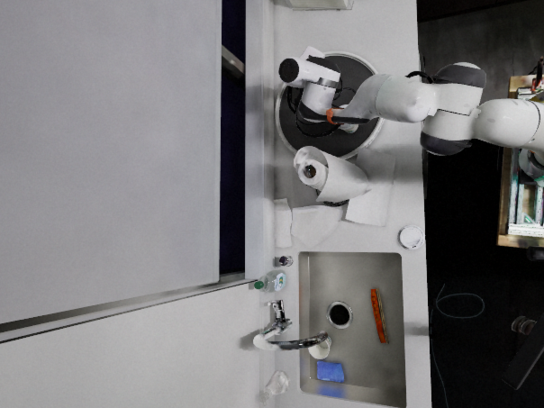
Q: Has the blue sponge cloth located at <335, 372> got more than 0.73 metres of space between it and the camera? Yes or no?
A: Yes.
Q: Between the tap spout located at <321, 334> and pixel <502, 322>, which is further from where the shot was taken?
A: Pixel <502, 322>.
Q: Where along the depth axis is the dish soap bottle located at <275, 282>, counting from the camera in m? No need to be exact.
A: 1.4 metres.
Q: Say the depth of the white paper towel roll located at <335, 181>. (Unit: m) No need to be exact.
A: 1.3 metres.
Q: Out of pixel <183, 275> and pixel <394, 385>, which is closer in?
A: Pixel <183, 275>.
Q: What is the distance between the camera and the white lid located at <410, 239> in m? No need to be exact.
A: 1.3 metres.
